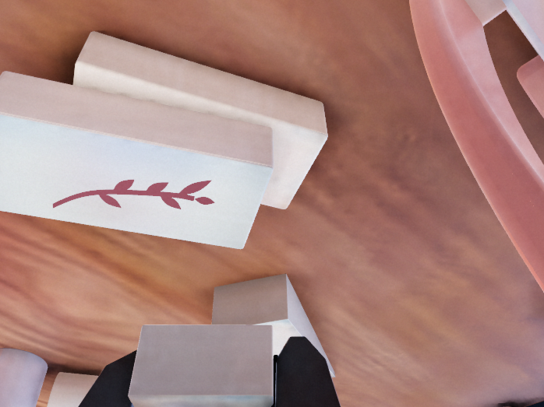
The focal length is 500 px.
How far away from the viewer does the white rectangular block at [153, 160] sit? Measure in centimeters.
approximately 10.9 centimeters
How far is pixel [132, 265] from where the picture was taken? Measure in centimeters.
approximately 18.6 centimeters
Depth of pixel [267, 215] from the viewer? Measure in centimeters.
approximately 16.7 centimeters
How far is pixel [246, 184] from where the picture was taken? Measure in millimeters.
approximately 115 millimeters
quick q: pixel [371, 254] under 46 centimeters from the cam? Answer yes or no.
yes
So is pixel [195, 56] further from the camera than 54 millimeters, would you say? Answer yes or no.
yes
